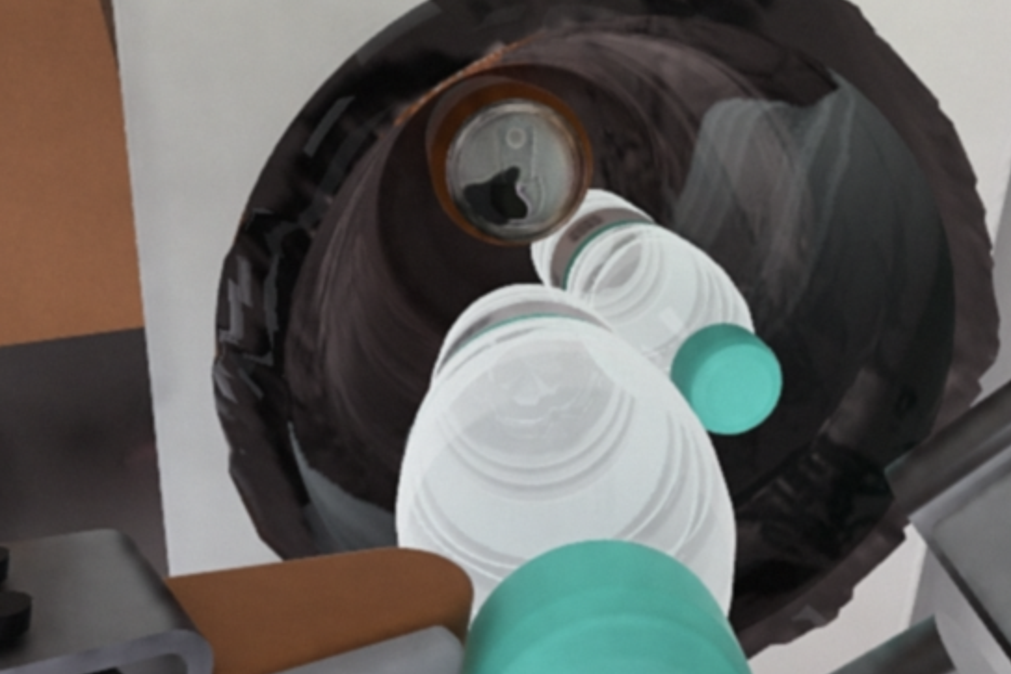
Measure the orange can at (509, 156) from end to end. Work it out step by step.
True size ≈ 6.6 cm
Opposite edges: (509, 77), (509, 244)
Apparent size = 244 - 77 = 167 px
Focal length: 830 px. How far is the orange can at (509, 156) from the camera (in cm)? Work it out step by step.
Depth = focal length · true size / apparent size = 830 · 6.6 / 167 = 32.8 cm
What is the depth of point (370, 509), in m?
0.233
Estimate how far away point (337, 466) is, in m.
0.224
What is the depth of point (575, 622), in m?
0.083
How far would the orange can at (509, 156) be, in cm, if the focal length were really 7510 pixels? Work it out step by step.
Depth = focal length · true size / apparent size = 7510 · 6.6 / 167 = 296.8 cm
